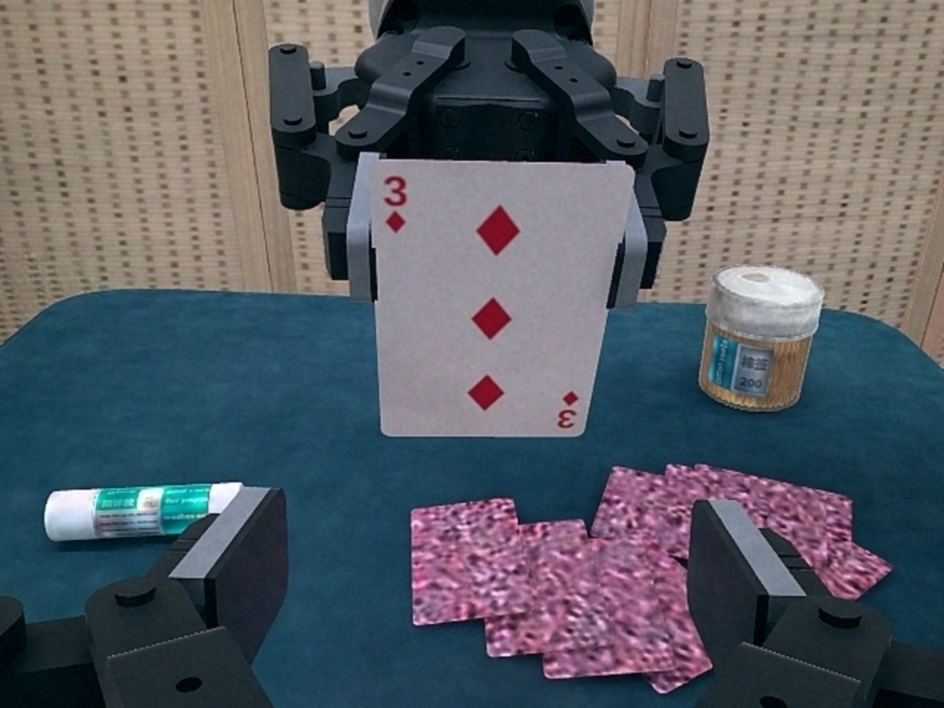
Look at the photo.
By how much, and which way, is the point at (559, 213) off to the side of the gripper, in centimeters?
1.5 centimeters right
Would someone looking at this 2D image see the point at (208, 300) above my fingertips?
yes
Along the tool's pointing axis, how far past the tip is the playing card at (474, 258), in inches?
1.9 inches
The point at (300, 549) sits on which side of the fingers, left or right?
left
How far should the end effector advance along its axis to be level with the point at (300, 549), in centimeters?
25.6 centimeters
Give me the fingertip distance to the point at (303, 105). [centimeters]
13.8 centimeters
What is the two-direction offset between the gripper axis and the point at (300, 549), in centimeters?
10.1 centimeters left, then 12.7 centimeters down
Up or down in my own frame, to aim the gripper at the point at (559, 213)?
up
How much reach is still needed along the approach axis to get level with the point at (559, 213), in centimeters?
4.5 centimeters
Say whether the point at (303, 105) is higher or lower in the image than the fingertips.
higher
